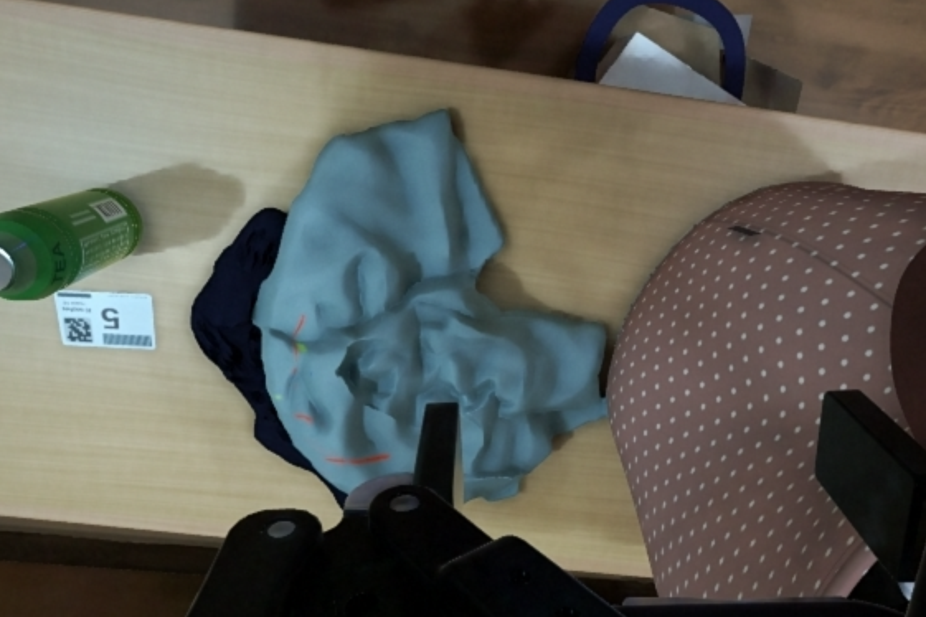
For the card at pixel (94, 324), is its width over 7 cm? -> nope
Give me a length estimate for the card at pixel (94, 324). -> It's 8.7 cm long.
